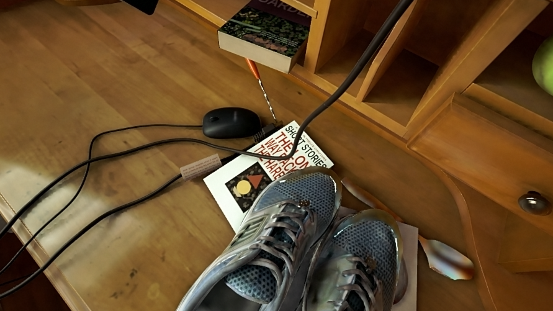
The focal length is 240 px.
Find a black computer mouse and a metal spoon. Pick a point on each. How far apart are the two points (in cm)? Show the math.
Black computer mouse: pixel (233, 123), depth ≈ 41.3 cm
Metal spoon: pixel (444, 264), depth ≈ 34.4 cm
Gap in the image plane ≈ 37.5 cm
Depth gap = 41.3 − 34.4 = 6.9 cm
Total distance = √(gap in the image plane² + depth gap²) = √(37.5² + 6.9²) = 38.1 cm
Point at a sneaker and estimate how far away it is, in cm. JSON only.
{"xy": [361, 289], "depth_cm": 24.6}
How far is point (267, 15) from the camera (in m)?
0.327
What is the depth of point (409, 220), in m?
0.379
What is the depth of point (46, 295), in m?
0.463
